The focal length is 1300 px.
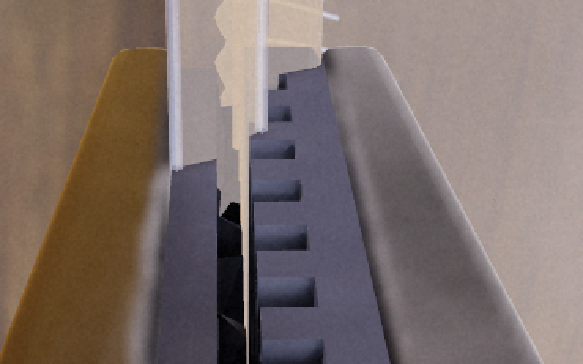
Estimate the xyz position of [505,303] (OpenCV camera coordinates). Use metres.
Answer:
(0.007, 0.004, 0.045)

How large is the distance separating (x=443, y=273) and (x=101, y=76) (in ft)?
0.254

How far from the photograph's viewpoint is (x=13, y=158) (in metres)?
0.120

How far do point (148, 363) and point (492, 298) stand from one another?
0.040 feet

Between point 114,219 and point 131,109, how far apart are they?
0.011 meters

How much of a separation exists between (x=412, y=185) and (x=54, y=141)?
7.3 cm

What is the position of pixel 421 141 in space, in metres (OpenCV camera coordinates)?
(0.006, -0.002, 0.058)

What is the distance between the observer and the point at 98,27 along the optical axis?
0.385 ft

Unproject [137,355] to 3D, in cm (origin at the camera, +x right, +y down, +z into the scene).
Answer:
(-0.5, 0.6, 4.2)

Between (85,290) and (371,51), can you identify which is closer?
(85,290)

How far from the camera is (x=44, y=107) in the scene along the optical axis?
119 millimetres

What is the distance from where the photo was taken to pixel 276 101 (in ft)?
0.200

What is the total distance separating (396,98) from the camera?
62 mm

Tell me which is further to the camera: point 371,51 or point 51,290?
point 371,51

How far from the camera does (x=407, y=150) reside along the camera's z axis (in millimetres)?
56

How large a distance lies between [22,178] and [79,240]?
75mm

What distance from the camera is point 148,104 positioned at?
2.39 inches

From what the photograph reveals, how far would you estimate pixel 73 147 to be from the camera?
122mm

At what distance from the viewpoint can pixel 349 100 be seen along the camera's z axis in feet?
0.202

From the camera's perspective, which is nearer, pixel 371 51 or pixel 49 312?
pixel 49 312
